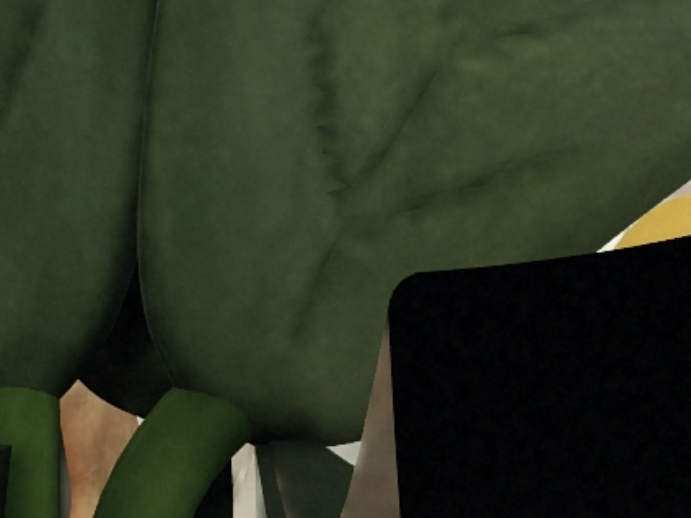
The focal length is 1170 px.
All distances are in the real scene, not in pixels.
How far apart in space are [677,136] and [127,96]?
44 mm

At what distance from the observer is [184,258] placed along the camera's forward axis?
86 millimetres

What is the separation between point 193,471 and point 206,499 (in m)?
0.016

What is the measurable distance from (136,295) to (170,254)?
2.3 cm

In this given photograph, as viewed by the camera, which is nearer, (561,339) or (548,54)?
(561,339)

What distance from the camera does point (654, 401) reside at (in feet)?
0.073

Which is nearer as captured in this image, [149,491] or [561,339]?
[561,339]

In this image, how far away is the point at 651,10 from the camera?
9.0cm

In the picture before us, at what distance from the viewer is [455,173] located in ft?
0.295

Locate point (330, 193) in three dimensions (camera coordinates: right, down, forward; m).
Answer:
(-0.001, -0.005, 0.088)

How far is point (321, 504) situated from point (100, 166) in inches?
1.53

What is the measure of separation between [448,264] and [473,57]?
0.63 inches

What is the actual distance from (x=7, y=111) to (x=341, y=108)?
2.7 cm

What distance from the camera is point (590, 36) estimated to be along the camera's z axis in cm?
8.9

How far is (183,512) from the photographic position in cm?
8.8

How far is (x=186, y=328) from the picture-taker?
87 mm

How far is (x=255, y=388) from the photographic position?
89 mm

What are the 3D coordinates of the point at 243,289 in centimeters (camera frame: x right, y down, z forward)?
(-0.8, 0.2, 8.7)

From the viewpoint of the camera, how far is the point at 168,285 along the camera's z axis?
0.284 ft

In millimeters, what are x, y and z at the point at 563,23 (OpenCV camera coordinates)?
(17, -18, 89)
